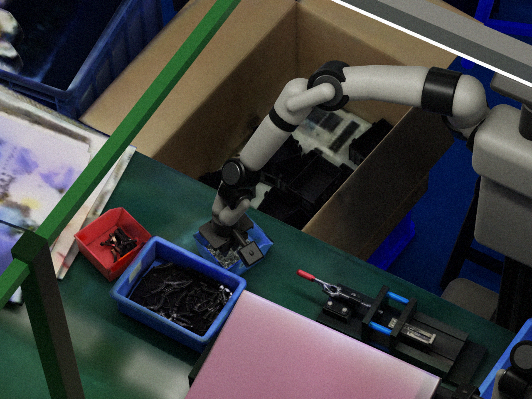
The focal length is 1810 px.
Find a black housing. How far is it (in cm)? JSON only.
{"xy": [326, 177], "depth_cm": 447.1}
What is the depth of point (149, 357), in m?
3.794
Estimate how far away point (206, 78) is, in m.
4.330
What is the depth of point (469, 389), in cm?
351.3
